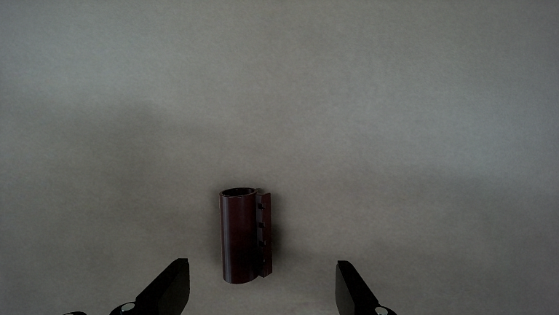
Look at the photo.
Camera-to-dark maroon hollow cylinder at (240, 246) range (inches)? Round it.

The dark maroon hollow cylinder at (240, 246) sits 7 inches from the camera.

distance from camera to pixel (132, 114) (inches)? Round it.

Pixel (132, 114) appears at a camera distance of 8 inches.

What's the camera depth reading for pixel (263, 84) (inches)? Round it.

The depth of pixel (263, 84) is 8 inches.

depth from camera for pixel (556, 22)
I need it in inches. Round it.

From where the picture was taken, pixel (556, 22) is about 8 inches away.

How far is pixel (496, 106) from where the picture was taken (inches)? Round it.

The image puts pixel (496, 106) at a depth of 8 inches.

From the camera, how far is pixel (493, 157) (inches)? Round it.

As far as I can tell, pixel (493, 157) is 8 inches from the camera.

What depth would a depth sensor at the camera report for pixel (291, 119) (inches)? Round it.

The camera sees pixel (291, 119) at a depth of 8 inches.

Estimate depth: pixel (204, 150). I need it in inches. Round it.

Pixel (204, 150) sits 8 inches from the camera.

